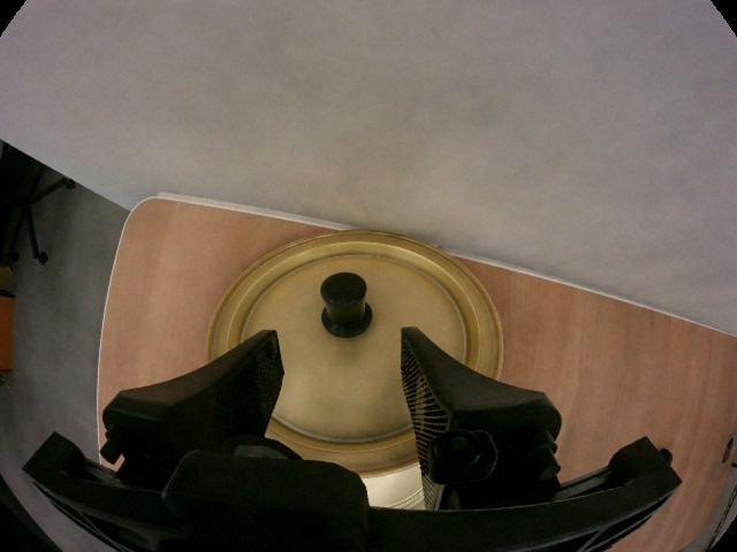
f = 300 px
How far is point (x=128, y=165) displaced sideways from the gripper fingers? Answer in millimetres. Answer: left by 173 millimetres
What horizontal-and-vertical displacement aligns the gripper with point (x=448, y=155)? Answer in millimetres. Answer: right by 42 millimetres, then up by 75 millimetres
What's the left-right separation from the fingertips to point (x=691, y=311)? Answer in millimetres. Answer: right by 382 millimetres
